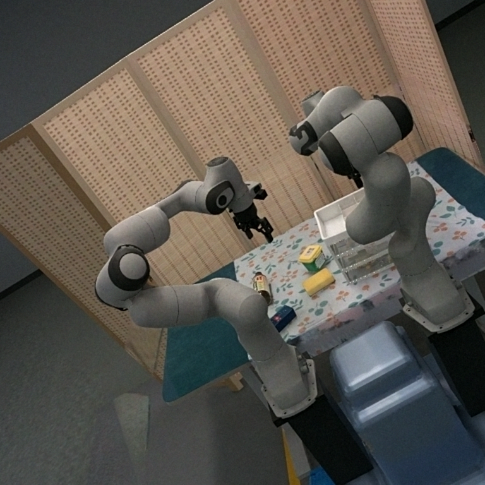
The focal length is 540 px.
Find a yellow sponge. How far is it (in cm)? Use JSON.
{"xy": [316, 285], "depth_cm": 195.2}
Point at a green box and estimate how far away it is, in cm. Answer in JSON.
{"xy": [311, 268], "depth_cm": 206.4}
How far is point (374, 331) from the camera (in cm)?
161.0
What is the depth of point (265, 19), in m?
2.235
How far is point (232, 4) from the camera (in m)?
2.188
